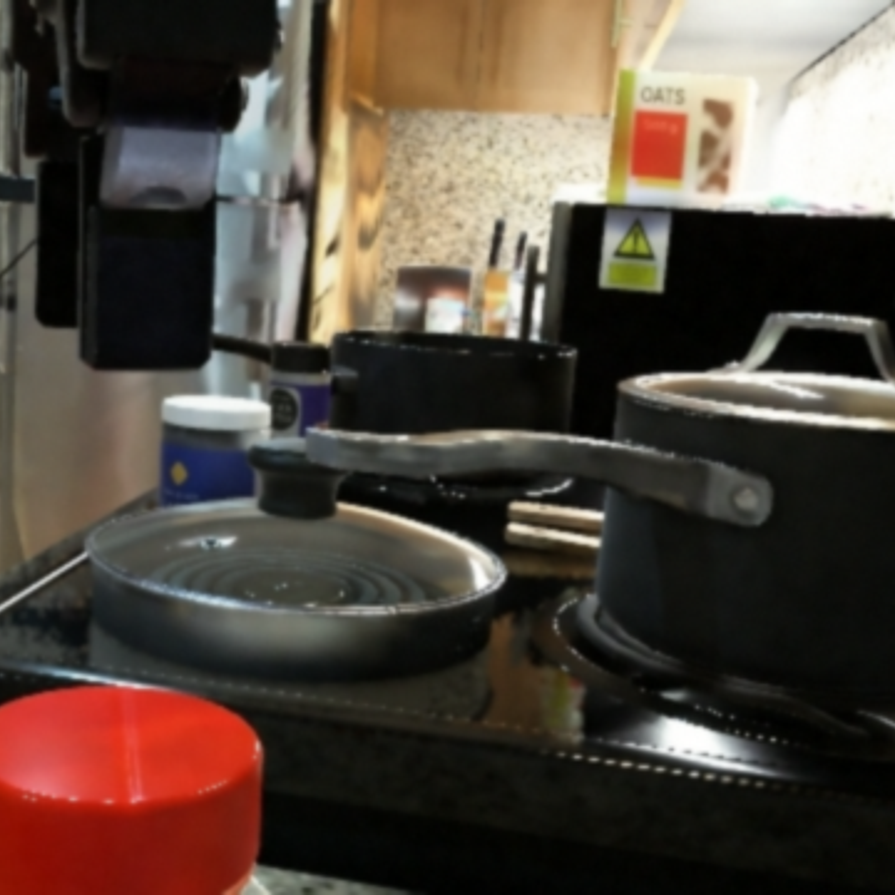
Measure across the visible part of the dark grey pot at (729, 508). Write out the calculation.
Physical span ≈ 10.4 cm
Edge pixels: (648, 643), (671, 410)
Span in the image = √((671 - 648)² + (643 - 410)²) = 234 px
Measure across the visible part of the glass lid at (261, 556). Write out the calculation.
Physical span ≈ 20.2 cm
Edge pixels: (84, 545), (507, 573)
Span in the image = √((507 - 84)² + (573 - 545)²) = 424 px
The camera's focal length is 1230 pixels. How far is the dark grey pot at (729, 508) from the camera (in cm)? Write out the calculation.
Depth = focal length × physical span / span in the image = 1230 × 10.4 / 234 = 54.7 cm
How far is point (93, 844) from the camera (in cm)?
19.9
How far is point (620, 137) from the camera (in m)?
1.43
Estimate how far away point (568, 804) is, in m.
0.45
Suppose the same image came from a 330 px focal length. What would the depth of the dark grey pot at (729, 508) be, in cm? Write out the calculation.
Depth = focal length × physical span / span in the image = 330 × 10.4 / 234 = 14.7 cm
